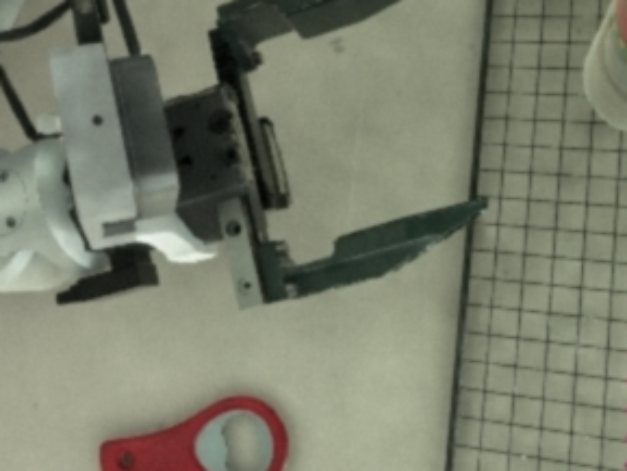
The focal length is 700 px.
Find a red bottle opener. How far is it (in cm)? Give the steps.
Pixel: (202, 433)
Endpoints: (100, 446), (288, 446)
Apparent size = 288 − 100 = 188 px
Physical size ≈ 9.6 cm
Distance = focal length × physical size ÷ apparent size = 700 × 9.6 ÷ 188 = 35.7 cm
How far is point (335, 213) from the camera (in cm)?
34.9
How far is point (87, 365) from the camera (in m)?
0.367
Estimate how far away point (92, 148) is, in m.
0.185
